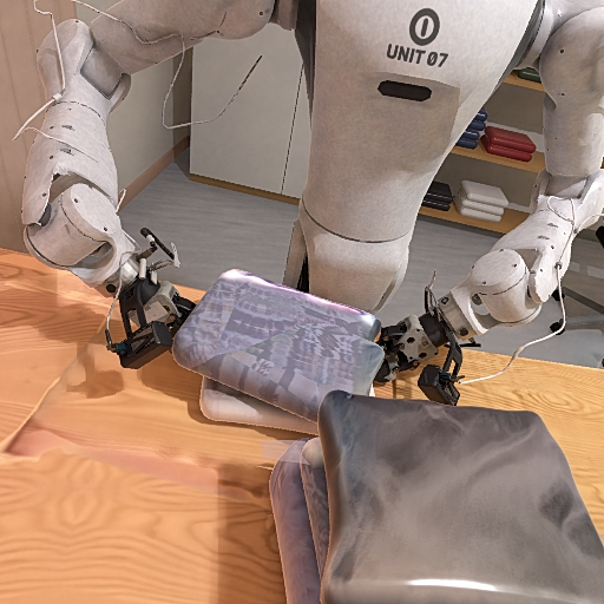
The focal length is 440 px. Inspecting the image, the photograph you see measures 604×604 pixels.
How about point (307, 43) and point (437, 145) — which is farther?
point (437, 145)

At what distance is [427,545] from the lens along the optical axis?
1.136 feet

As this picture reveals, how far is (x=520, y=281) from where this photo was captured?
0.620m

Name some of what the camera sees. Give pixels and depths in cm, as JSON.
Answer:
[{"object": "lavender-grey packet", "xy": [271, 345], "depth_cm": 61.0}]

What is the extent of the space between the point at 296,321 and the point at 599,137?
0.564 meters

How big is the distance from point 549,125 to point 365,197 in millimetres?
318

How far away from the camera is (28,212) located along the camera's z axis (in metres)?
0.535

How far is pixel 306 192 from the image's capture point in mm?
822

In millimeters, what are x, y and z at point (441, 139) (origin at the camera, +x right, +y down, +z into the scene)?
(203, -236, 647)

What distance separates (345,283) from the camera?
0.846 m

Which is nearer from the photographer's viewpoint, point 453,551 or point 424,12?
point 453,551

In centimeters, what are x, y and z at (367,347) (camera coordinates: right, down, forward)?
(9.6, 6.7, 65.3)

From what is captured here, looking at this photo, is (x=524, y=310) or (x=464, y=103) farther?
(x=524, y=310)

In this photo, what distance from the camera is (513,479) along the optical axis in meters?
0.402

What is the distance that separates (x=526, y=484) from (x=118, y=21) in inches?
29.70

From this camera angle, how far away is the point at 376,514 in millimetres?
358

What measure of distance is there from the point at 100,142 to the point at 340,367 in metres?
0.467

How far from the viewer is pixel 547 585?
0.340 m
